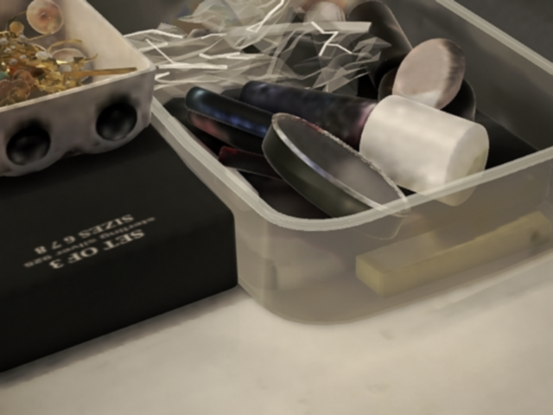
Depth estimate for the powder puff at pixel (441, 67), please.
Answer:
0.581 m
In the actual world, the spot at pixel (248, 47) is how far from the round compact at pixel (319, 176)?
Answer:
0.175 m
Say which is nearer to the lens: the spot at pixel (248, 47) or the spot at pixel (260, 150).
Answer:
the spot at pixel (260, 150)
